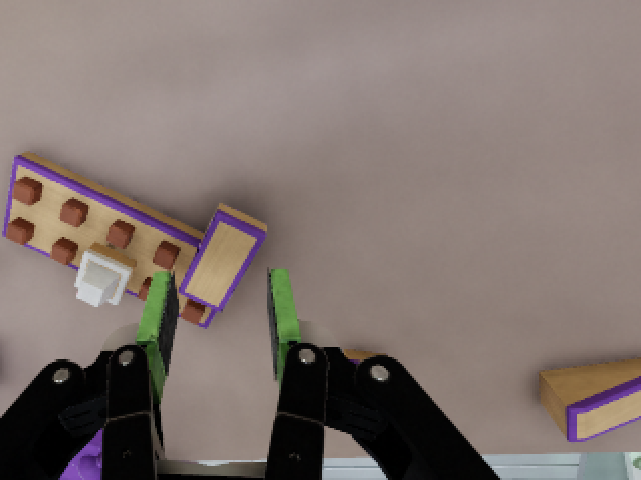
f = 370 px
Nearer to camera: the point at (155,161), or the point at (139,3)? point at (139,3)
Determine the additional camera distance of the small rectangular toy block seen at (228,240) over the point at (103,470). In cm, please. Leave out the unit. 13.4
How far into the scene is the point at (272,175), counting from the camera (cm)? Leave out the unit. 22.5
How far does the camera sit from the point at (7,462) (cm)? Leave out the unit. 7.1
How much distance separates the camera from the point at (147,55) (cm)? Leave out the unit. 18.5
